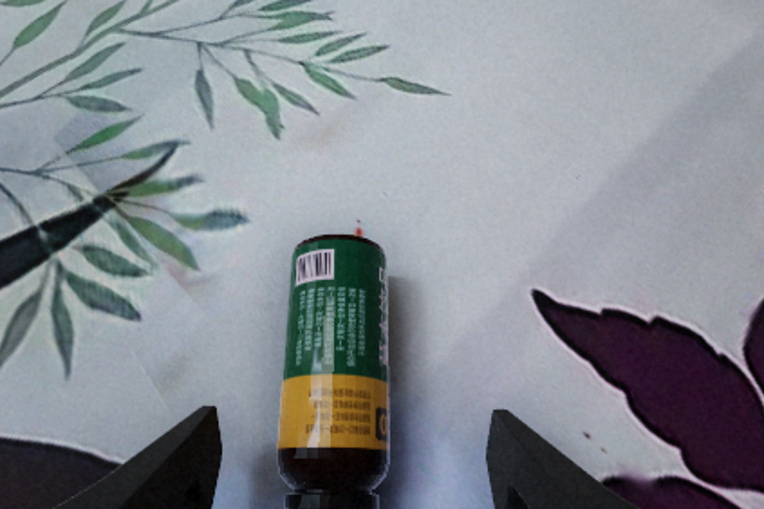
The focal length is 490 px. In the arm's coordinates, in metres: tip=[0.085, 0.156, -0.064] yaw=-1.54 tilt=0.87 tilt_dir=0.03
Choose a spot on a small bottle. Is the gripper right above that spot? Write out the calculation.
Small bottle: pixel (331, 277)
Spot straight below the gripper: (354, 436)
Error right in the image ≈ -0.005 m
Error up in the image ≈ 0.032 m
Image right, in the arm's axes = (cos(yaw), sin(yaw)) = (cos(-1.54), sin(-1.54)) = (0.031, -1.000)
Image up, in the arm's axes = (-sin(yaw), cos(yaw)) = (1.000, 0.031)
Move = error right · image right + error up · image up = -0.005 · (0.031, -1.000) + 0.032 · (1.000, 0.031) = (0.032, 0.006) m
Target = tip + move = (0.085, 0.156) + (0.032, 0.006) = (0.117, 0.162) m
Distance to move = √(0.032² + 0.006²) = 0.033 m
Lined up (within 0.02 m)? 0.033 ≥ 0.02, so no
